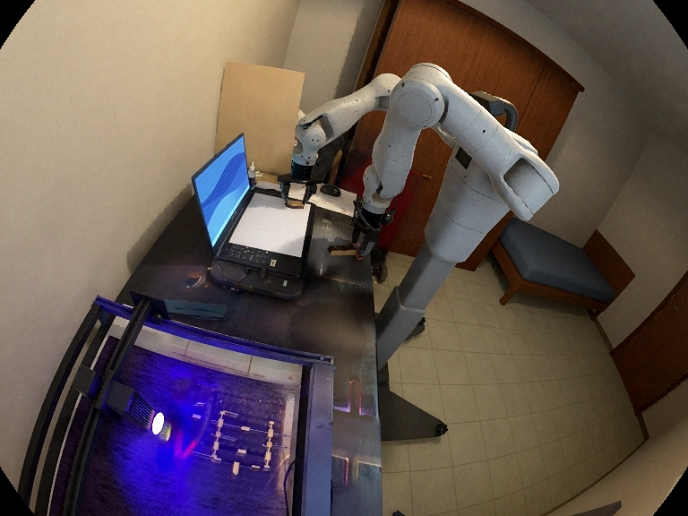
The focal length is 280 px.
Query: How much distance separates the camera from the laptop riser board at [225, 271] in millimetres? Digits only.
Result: 672
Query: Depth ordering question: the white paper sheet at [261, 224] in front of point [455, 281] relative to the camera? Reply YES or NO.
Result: YES.
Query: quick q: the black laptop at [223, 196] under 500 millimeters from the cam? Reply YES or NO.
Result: NO.
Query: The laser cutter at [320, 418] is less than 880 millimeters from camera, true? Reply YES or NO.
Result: YES.
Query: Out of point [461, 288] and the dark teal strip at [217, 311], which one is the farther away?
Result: point [461, 288]
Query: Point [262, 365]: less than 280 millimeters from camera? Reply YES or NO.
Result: NO.
